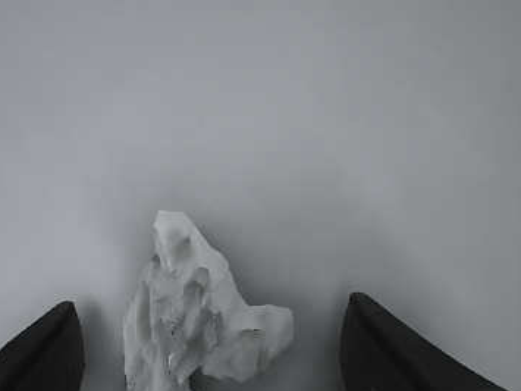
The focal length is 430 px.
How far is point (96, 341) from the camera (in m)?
0.13
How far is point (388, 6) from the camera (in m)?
0.16
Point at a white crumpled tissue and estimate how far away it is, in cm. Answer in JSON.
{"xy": [182, 290], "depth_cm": 10.6}
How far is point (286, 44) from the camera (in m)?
0.16
